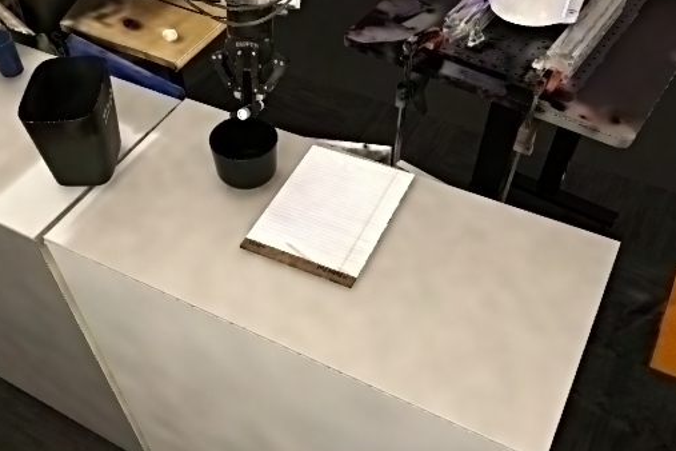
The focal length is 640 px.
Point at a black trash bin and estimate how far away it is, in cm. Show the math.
Position in the image: (62, 87)
Opposite edges: (57, 57), (79, 186)
Size in the image = √((79 − 57)² + (186 − 57)²) = 131 px
Physical size ≈ 24.3 cm
Distance = focal length × physical size / size in the image = 640 × 24.3 / 131 = 118.7 cm
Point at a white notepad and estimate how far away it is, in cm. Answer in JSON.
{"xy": [327, 210], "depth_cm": 118.1}
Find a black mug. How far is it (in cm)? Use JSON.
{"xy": [252, 151], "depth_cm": 127.8}
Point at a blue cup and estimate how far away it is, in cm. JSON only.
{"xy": [3, 43], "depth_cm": 146.1}
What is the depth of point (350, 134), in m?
2.93
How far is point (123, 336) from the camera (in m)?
1.34
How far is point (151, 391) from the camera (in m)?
1.52
